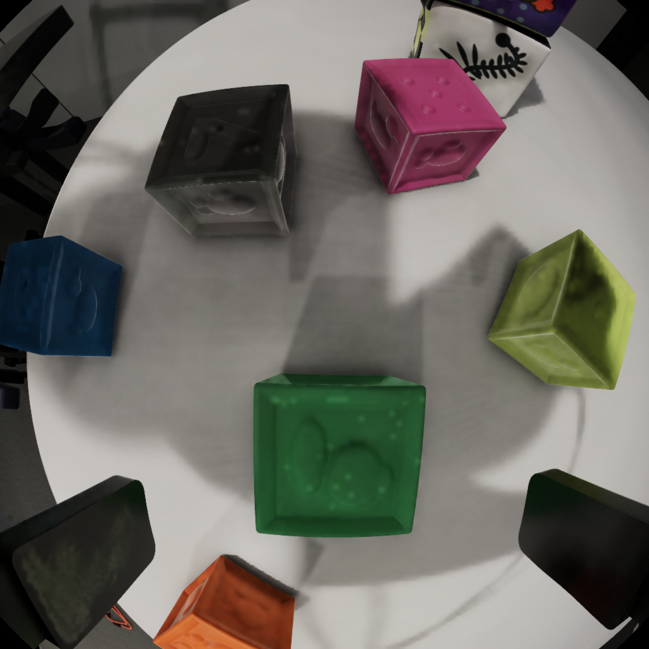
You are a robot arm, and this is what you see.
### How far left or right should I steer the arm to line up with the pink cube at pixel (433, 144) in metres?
Looks like 0.046 meters right.

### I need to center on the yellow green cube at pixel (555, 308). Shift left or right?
The answer is right.

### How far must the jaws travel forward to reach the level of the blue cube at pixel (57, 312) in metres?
The blue cube at pixel (57, 312) is 0.032 meters ahead.

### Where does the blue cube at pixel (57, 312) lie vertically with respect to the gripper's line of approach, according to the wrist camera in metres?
That's 0.054 meters up, gripper frame.

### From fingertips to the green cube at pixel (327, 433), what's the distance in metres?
That's about 0.030 meters.

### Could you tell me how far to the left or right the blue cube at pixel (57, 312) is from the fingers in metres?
That's 0.126 meters left.

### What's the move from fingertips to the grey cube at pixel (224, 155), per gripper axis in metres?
Go 0.043 meters left, 0.115 meters up and 0.026 meters forward.

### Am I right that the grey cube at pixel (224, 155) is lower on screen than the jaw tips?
No.

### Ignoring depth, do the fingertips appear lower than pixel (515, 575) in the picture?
No.

